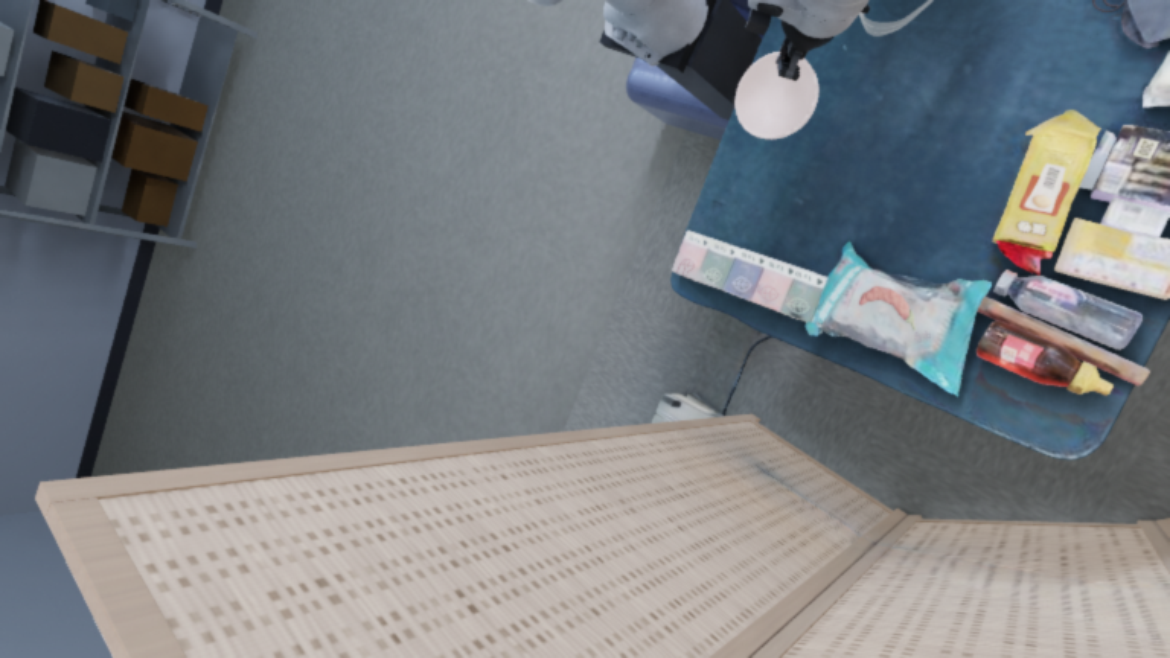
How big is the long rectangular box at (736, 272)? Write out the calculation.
True size ≈ 26.7 cm
Opposite edges: (678, 253), (819, 300)
Size in pixels = sqrt((819 - 678)^2 + (300 - 253)^2) = 149 px
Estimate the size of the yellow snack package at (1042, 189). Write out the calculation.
True size ≈ 21.2 cm
Opposite edges: (1016, 264), (1071, 109)
Size in pixels = sqrt((1071 - 1016)^2 + (264 - 109)^2) = 164 px
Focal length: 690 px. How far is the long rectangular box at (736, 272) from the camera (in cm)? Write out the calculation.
Depth = focal length * true size / size in pixels = 690 * 26.7 / 149 = 123.6 cm
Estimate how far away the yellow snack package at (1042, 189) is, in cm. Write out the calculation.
Depth = focal length * true size / size in pixels = 690 * 21.2 / 164 = 89.2 cm
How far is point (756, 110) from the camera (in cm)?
105.1
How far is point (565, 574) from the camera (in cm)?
83.6
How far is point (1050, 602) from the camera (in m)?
0.992
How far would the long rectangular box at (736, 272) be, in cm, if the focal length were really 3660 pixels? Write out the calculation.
Depth = focal length * true size / size in pixels = 3660 * 26.7 / 149 = 655.9 cm
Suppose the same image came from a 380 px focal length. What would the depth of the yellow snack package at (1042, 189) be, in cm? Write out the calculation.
Depth = focal length * true size / size in pixels = 380 * 21.2 / 164 = 49.1 cm
